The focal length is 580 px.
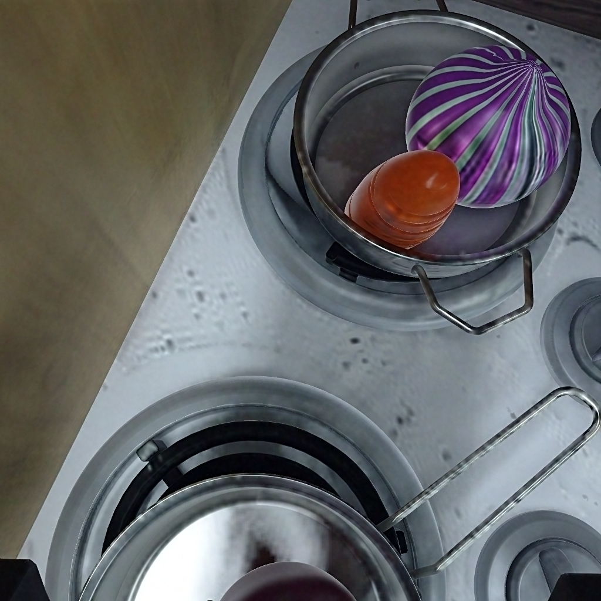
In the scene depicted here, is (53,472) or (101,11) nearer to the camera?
(101,11)

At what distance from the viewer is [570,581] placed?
0.048 meters

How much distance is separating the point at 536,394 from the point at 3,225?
188 mm

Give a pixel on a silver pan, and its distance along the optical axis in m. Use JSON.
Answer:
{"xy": [165, 566], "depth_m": 0.180}

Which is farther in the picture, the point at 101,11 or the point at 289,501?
the point at 289,501

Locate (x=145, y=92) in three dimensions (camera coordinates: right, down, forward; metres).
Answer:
(-0.044, -0.059, 0.164)

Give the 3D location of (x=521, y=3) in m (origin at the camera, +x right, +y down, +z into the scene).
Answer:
(0.101, -0.135, 0.263)

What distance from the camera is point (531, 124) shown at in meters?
0.174

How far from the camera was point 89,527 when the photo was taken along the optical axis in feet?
0.644

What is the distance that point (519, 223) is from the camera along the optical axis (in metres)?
0.215

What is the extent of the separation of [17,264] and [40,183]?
0.020 metres

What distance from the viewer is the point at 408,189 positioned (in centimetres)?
15.9

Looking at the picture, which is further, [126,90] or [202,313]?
[202,313]

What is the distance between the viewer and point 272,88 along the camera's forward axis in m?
0.242

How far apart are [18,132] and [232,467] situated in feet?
0.394

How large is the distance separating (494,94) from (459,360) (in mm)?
98

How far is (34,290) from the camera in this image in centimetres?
14.6

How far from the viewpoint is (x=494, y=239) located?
0.214 m
